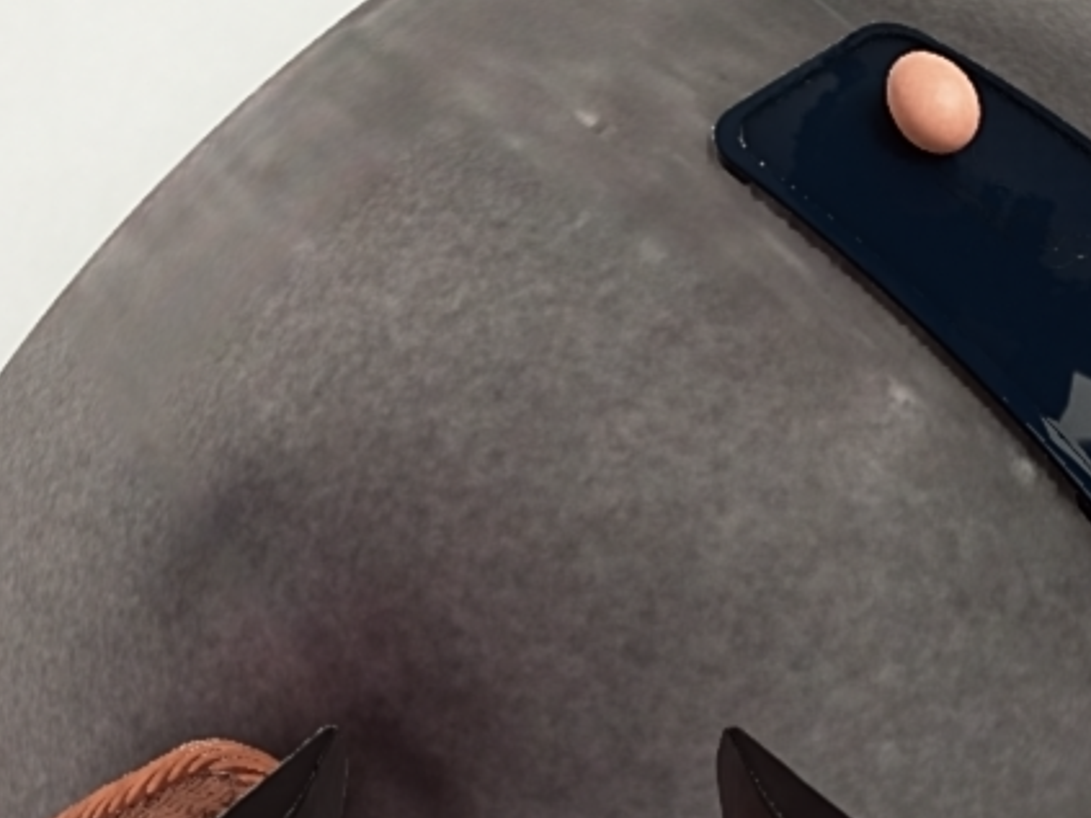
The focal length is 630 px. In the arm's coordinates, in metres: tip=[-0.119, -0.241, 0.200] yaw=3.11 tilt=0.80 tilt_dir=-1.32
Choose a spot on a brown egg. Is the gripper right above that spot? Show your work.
Brown egg: at (932, 125)
Spot straight below the gripper: (632, 711)
Gap right in the picture ≈ 0.152 m
Gap up in the picture ≈ 0.200 m
Picture right, in the arm's axes = (cos(yaw), sin(yaw)) = (cos(3.11), sin(3.11)) = (-1.000, 0.032)
Picture up, in the arm's axes = (-sin(yaw), cos(yaw)) = (-0.032, -1.000)
Move = gap right × picture right + gap up × picture up = 0.152 × (-1.000, 0.032) + 0.200 × (-0.032, -1.000) = (-0.158, -0.195) m
Goal = tip + move = (-0.119, -0.241) + (-0.158, -0.195) = (-0.277, -0.436) m
Length of the move = √((-0.158)² + (-0.195)²) = 0.251 m
Lined up (within 0.02 m)? 0.251 ≥ 0.02, so no
